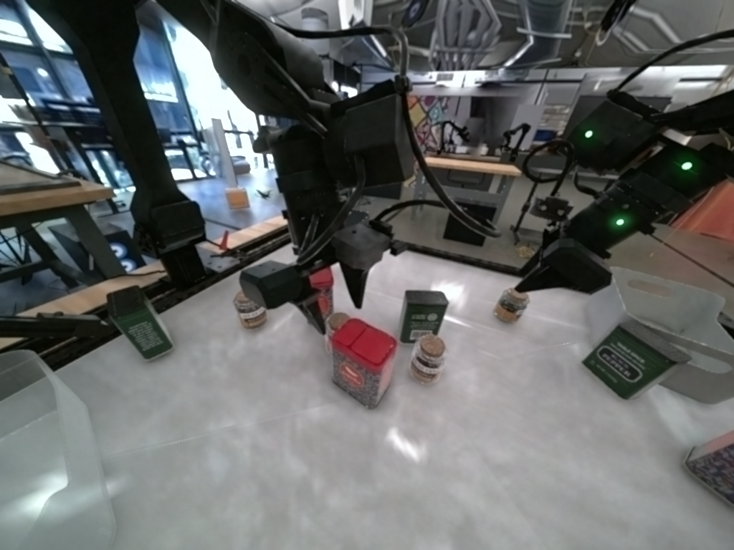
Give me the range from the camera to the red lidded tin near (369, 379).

22.5 centimetres

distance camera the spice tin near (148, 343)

28.0 centimetres

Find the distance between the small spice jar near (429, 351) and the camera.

25.6 centimetres

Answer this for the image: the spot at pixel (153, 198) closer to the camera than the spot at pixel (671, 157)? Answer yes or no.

No

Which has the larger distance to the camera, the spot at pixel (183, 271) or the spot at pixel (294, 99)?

The spot at pixel (183, 271)

